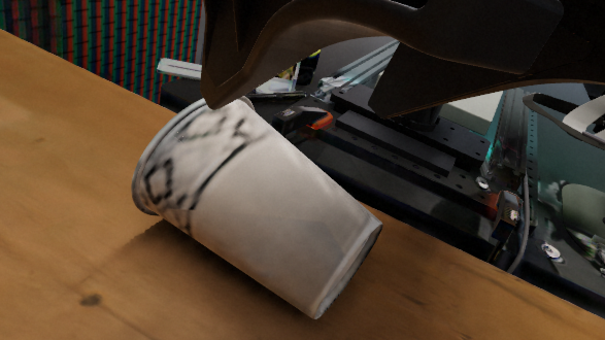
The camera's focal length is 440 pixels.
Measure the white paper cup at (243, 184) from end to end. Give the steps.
True span: about 11.4 cm
Edge pixels: (158, 131), (363, 260)
Apparent span = sqrt((363 - 158)^2 + (260 - 131)^2) = 242 px
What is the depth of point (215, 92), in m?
0.137
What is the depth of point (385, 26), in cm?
5.2
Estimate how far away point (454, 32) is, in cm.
4.7
